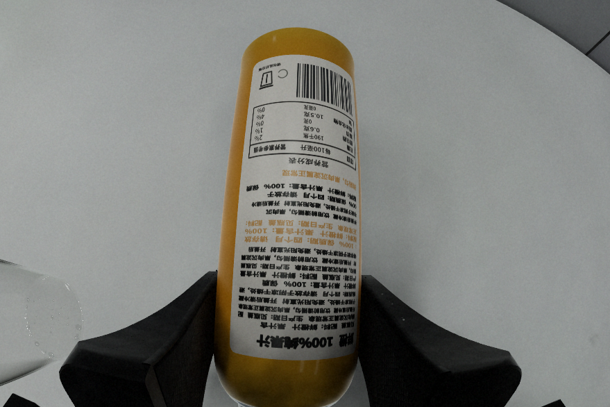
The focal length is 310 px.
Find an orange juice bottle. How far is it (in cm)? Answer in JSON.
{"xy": [299, 321], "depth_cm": 8.6}
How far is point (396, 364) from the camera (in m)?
0.071
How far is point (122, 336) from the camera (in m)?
0.064
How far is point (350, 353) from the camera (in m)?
0.092
